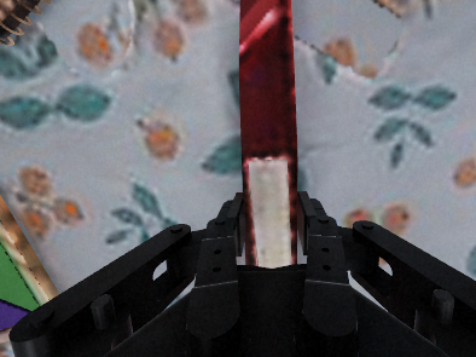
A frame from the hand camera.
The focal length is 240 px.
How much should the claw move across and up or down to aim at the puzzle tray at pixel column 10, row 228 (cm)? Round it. Left: 19cm; down: 2cm.
